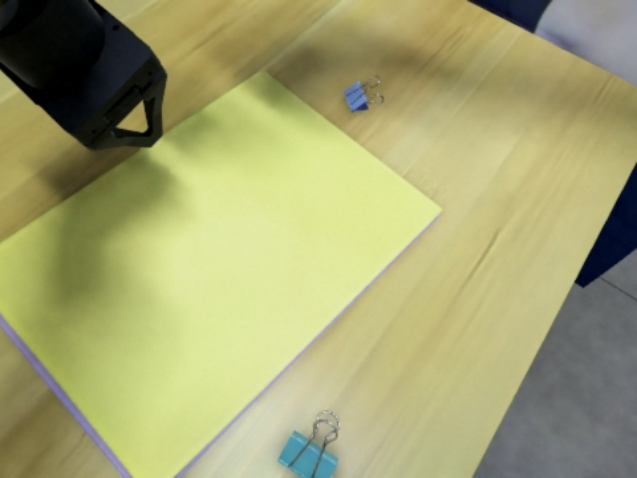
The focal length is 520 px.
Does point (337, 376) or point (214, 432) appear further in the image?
point (337, 376)

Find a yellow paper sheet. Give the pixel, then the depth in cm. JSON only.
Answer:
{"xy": [246, 279], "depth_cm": 37.4}

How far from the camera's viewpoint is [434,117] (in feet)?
1.573

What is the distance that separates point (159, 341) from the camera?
344 millimetres

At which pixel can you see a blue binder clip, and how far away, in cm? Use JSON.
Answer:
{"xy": [354, 94], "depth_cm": 47.0}

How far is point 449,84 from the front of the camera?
503 millimetres

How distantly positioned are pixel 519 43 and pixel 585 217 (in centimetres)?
21.1

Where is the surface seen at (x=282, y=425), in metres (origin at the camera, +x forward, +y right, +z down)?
(0.331, -0.024, 0.120)

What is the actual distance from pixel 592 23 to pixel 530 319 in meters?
0.316

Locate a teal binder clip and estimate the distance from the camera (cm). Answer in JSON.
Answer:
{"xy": [312, 457], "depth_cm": 31.2}

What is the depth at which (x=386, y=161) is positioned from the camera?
1.469 ft

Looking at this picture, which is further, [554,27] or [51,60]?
[554,27]

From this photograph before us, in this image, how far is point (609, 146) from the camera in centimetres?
48.7

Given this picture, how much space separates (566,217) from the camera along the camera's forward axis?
441mm

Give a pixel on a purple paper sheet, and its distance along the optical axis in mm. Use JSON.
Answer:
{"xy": [101, 442], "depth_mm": 311}

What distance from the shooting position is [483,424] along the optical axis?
348 mm

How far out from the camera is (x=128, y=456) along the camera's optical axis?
0.307m

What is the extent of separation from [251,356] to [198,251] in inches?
3.51

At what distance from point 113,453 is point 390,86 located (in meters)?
0.383

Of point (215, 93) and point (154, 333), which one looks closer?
point (154, 333)

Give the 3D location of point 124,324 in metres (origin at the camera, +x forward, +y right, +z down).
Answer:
(0.346, -0.133, 0.059)
